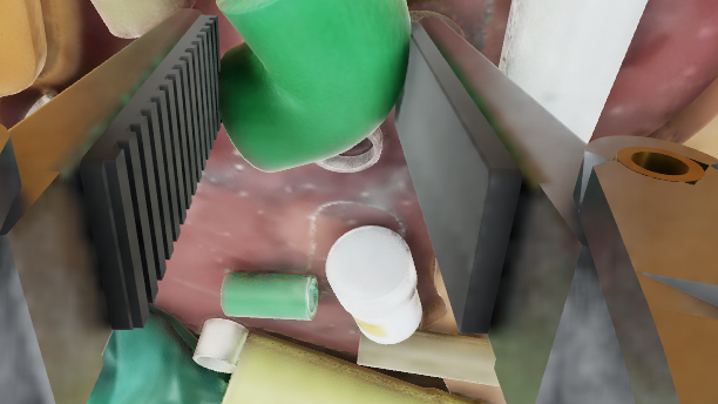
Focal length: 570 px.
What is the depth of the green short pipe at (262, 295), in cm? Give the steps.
Real span ≈ 4.5 cm
Opposite edges: (220, 294), (317, 297)
Apparent span = √((317 − 220)² + (297 − 294)²) = 97 px
Distance from the camera = focal length × real span / apparent span = 570 × 4.5 / 97 = 26.4 cm
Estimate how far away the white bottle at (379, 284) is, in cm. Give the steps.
Real span ≈ 3.1 cm
Opposite edges: (336, 296), (416, 274)
Apparent span = √((416 − 336)² + (296 − 274)²) = 83 px
Distance from the camera = focal length × real span / apparent span = 570 × 3.1 / 83 = 21.3 cm
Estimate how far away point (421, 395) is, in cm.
32.1
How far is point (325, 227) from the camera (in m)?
0.233
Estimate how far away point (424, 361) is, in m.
0.262
